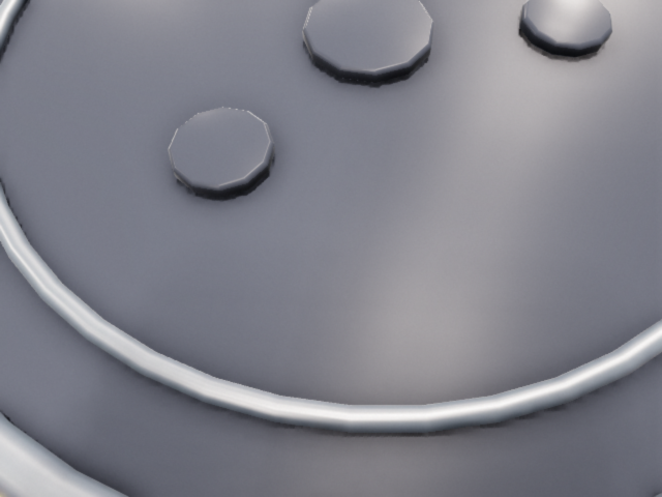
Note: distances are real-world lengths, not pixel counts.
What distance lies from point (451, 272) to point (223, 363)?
0.013 metres

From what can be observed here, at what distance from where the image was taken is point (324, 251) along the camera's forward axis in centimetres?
2.8

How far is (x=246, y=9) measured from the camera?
3.7 centimetres

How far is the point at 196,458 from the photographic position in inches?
0.91

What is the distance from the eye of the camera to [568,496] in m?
0.022

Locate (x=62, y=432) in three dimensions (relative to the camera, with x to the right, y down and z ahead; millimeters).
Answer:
(-12, 8, 24)

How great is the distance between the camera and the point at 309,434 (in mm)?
24

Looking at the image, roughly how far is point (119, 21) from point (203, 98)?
10 millimetres

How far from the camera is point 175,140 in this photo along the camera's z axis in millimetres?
30

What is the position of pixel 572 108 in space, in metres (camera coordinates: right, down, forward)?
(0.015, -0.009, 0.033)

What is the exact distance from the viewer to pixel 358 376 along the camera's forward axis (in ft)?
0.082

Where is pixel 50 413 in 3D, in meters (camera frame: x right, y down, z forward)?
(-0.013, 0.008, 0.024)

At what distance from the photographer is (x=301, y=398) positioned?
0.96 inches

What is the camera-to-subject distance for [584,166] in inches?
1.21

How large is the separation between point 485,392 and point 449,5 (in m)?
0.028
